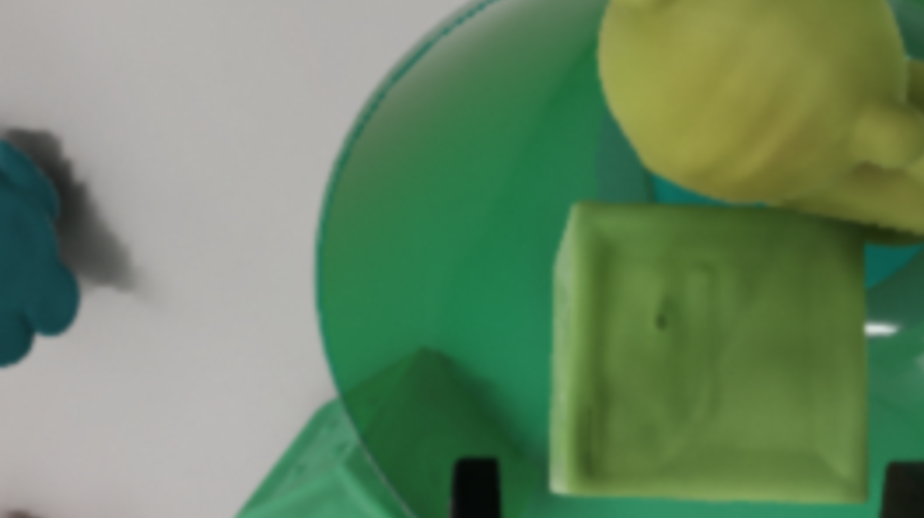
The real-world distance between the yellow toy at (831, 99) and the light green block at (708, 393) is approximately 6cm.
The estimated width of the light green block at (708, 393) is 6cm.
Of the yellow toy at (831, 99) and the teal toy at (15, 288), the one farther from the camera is the teal toy.
